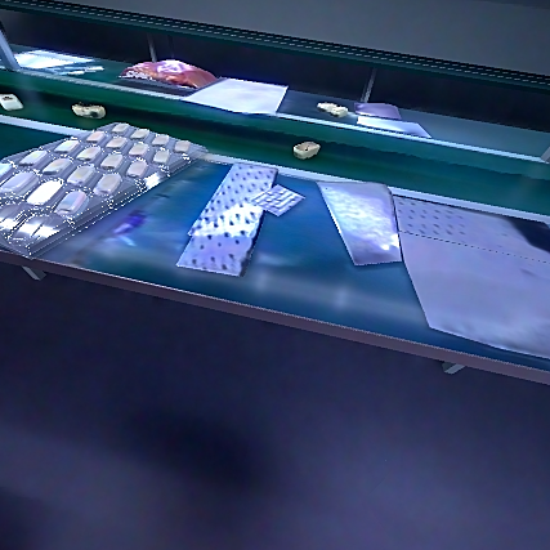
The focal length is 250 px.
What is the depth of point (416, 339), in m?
0.322
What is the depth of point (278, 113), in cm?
90.3
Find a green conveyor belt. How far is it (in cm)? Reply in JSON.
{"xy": [509, 189], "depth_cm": 66.7}
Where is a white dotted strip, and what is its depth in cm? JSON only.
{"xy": [213, 237], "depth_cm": 41.1}
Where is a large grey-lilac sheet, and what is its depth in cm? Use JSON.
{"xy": [548, 305], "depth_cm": 38.1}
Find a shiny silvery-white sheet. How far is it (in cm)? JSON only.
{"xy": [360, 206], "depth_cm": 52.1}
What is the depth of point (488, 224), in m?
0.524
